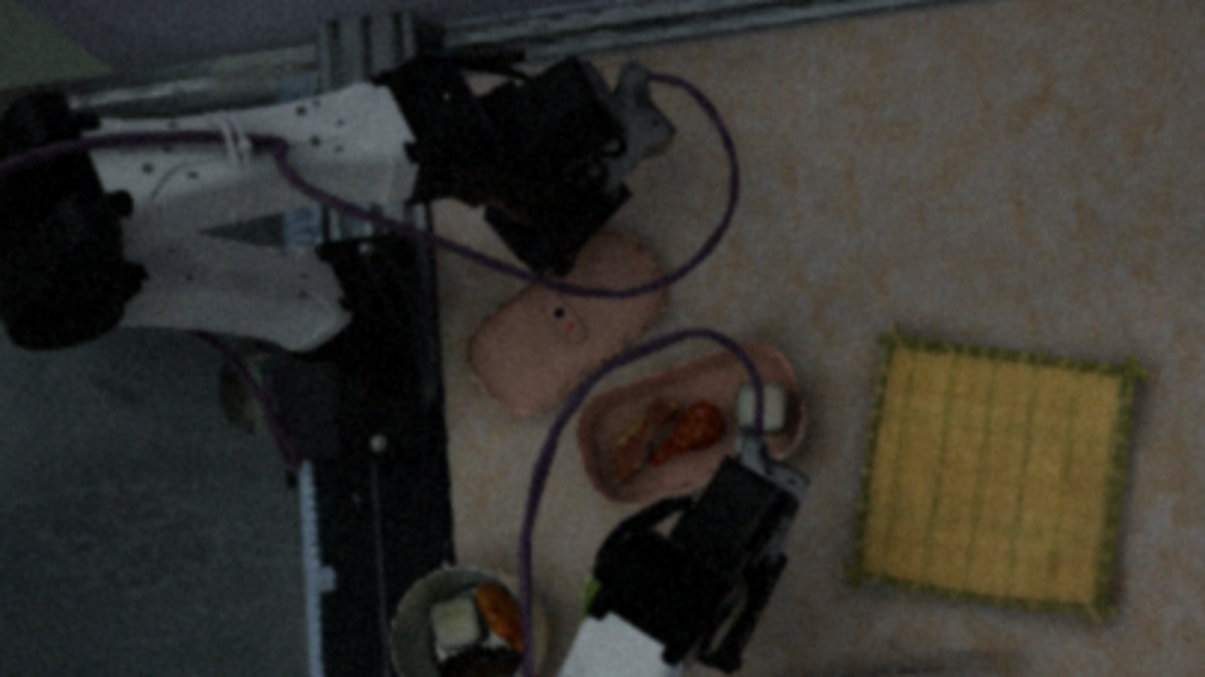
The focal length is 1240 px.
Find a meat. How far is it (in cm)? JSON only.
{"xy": [630, 461], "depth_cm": 105.1}
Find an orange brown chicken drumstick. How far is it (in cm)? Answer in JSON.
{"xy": [690, 429], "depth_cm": 104.6}
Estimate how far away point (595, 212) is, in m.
0.962
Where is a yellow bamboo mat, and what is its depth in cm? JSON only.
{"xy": [1004, 446], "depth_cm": 104.0}
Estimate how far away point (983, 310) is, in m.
1.061
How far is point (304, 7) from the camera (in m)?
1.122
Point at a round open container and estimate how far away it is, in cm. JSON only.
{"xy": [411, 657], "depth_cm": 102.4}
